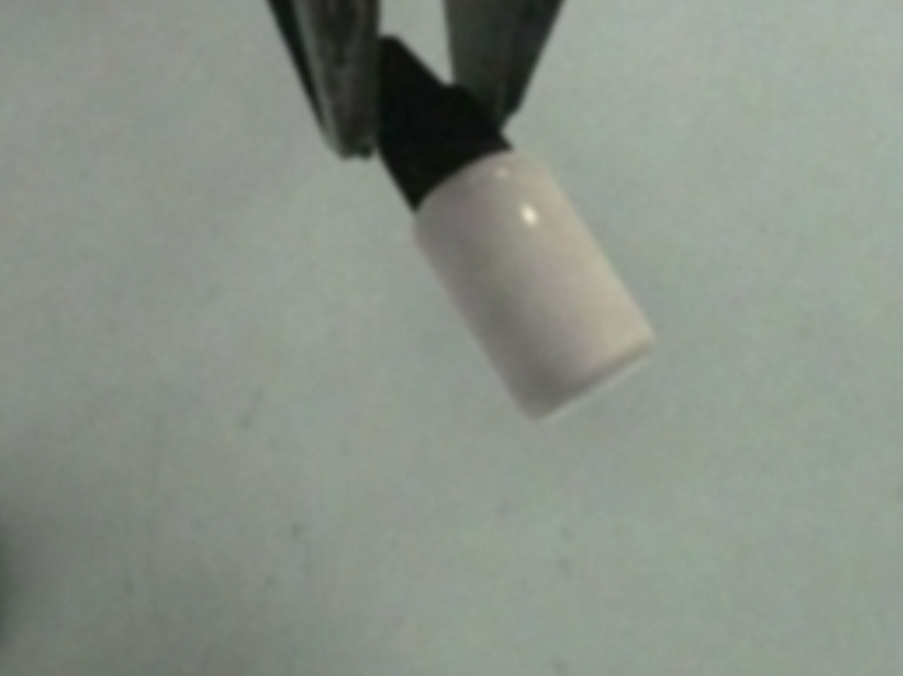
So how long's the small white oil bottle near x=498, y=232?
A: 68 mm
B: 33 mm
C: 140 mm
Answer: B
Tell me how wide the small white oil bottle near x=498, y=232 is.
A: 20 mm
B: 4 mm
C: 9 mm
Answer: A
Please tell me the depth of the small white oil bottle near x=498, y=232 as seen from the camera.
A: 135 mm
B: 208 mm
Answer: A
